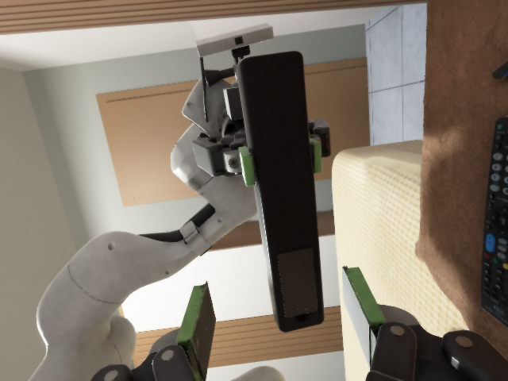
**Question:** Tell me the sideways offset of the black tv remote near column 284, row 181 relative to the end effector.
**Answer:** Roughly 10 millimetres right.

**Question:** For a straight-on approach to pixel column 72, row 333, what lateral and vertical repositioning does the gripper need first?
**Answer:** 285 millimetres left and 246 millimetres down, roughly.

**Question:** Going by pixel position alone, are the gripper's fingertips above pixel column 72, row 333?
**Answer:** Yes.

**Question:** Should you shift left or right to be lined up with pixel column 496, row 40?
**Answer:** For pixel column 496, row 40, it's right.

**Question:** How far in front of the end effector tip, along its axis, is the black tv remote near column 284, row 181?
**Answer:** 73 millimetres.

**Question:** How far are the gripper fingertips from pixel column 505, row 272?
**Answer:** It measures 251 millimetres.

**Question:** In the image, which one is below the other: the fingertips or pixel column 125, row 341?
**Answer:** Pixel column 125, row 341 appears below the fingertips in the image.

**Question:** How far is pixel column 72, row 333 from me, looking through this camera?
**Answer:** It's 431 millimetres away.

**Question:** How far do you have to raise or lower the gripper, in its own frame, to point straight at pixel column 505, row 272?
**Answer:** Move the gripper 63 millimetres down.

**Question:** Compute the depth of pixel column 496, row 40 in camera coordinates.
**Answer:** Close to 267 millimetres.

